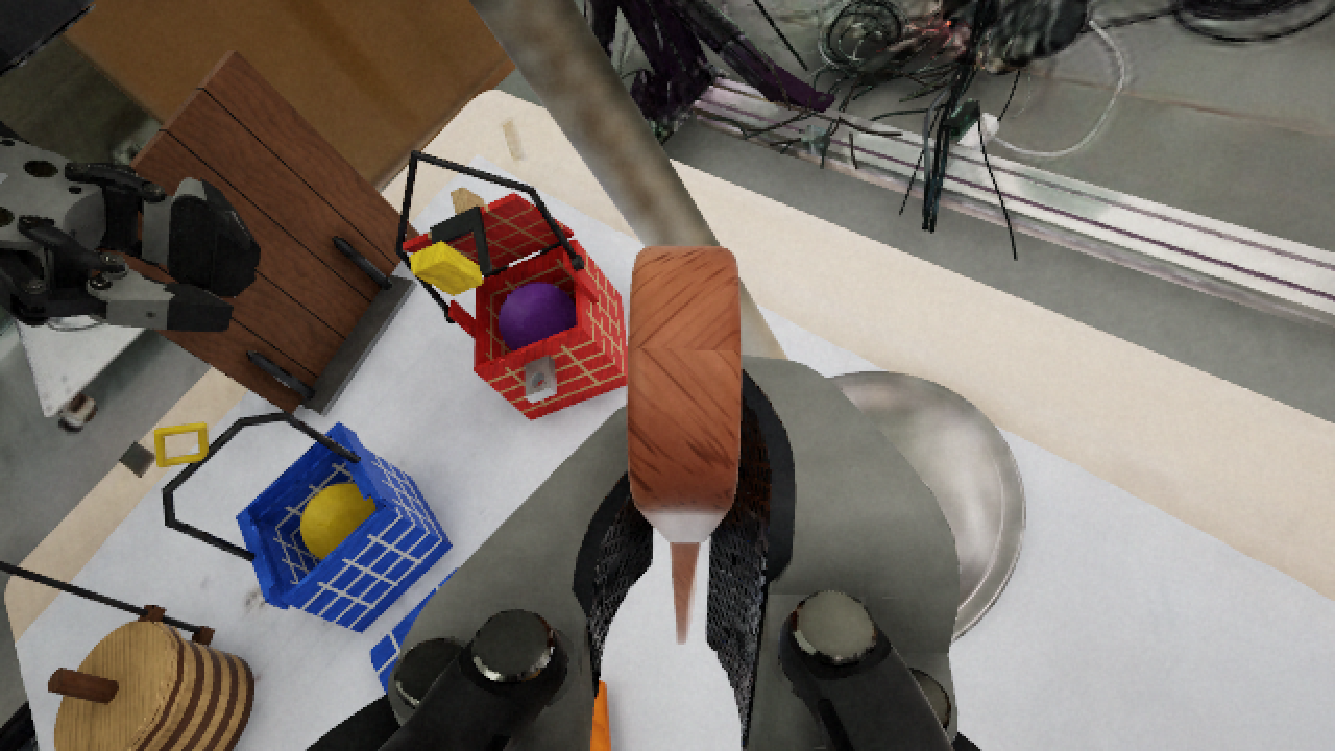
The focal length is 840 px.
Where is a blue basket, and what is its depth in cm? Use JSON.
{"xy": [391, 560], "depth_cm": 46.7}
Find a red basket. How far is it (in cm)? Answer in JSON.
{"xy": [518, 380], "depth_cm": 48.1}
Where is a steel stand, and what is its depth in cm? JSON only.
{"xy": [593, 117], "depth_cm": 19.5}
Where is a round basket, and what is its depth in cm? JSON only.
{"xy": [153, 685], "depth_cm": 44.2}
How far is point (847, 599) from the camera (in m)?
0.08
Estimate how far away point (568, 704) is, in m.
0.09
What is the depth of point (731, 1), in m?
1.80
